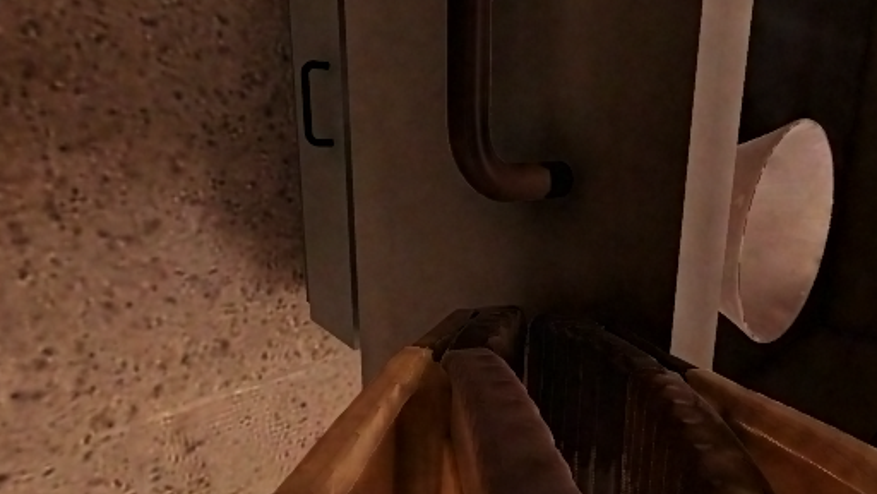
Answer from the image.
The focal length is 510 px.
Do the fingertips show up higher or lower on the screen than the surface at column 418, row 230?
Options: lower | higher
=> lower
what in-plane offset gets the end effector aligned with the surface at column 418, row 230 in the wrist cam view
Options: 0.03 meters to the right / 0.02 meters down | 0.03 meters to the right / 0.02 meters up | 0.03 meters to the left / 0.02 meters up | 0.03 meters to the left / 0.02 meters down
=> 0.03 meters to the left / 0.02 meters up
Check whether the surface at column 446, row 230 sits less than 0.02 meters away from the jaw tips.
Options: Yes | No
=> No
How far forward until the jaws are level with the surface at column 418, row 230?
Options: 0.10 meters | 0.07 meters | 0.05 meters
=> 0.05 meters
